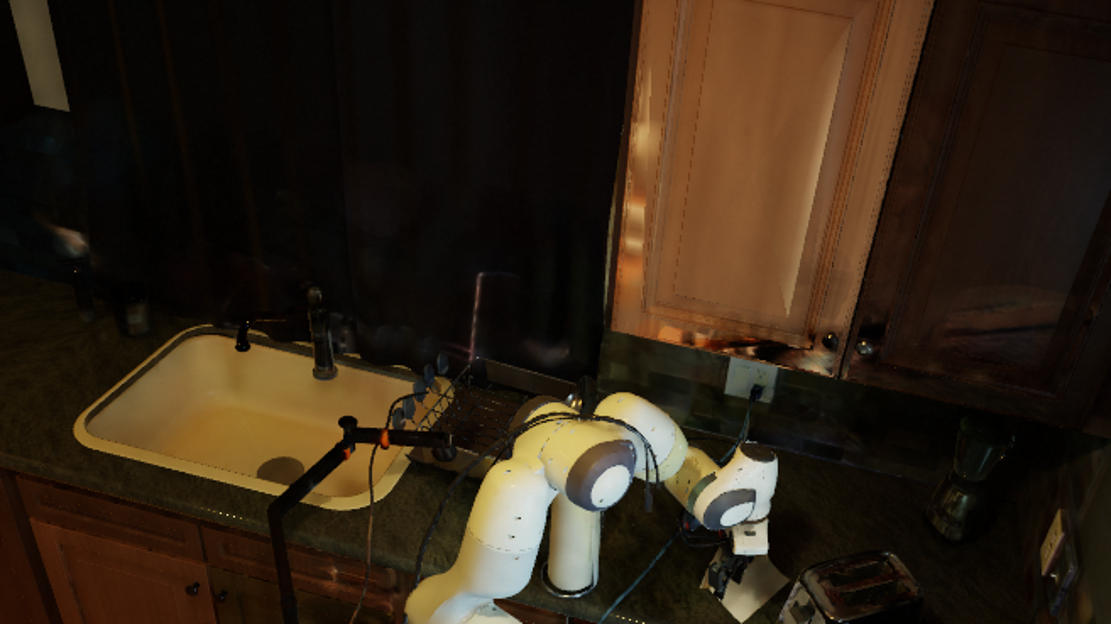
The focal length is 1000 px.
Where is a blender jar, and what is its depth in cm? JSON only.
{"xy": [981, 454], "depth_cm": 210.0}
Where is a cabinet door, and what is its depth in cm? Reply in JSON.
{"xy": [727, 163], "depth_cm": 165.0}
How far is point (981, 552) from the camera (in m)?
2.22
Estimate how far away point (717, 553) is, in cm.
212.2
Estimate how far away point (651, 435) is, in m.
1.51
